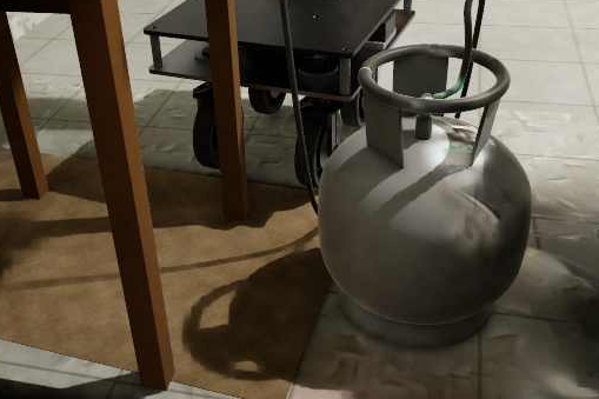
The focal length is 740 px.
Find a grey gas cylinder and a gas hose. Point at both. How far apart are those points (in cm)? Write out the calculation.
Grey gas cylinder: pixel (433, 272), depth ≈ 112.9 cm
Gas hose: pixel (458, 86), depth ≈ 118.2 cm
Gap in the image plane ≈ 29.7 cm
Depth gap = 118.2 − 112.9 = 5.3 cm
Straight-line distance = √(gap in the image plane² + depth gap²) = √(29.7² + 5.3²) = 30.2 cm
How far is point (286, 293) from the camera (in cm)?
140.8
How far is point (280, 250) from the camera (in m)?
1.524
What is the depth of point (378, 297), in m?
1.194
